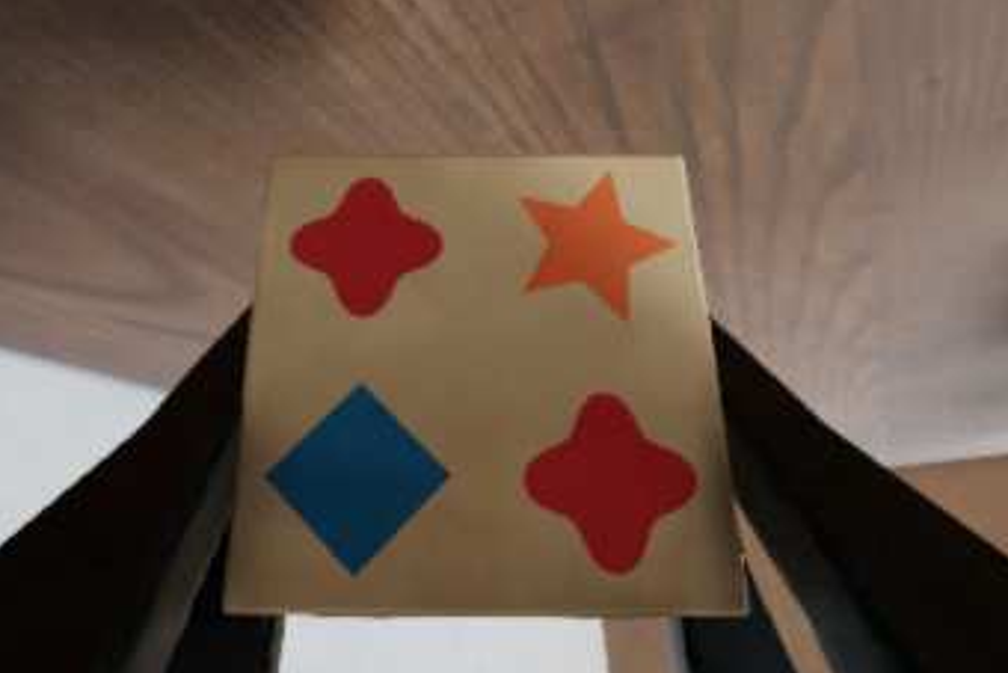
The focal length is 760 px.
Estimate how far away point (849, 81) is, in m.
0.195
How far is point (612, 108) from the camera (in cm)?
20.0
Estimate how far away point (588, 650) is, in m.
0.863
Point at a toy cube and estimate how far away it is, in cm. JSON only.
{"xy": [555, 389], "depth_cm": 7.9}
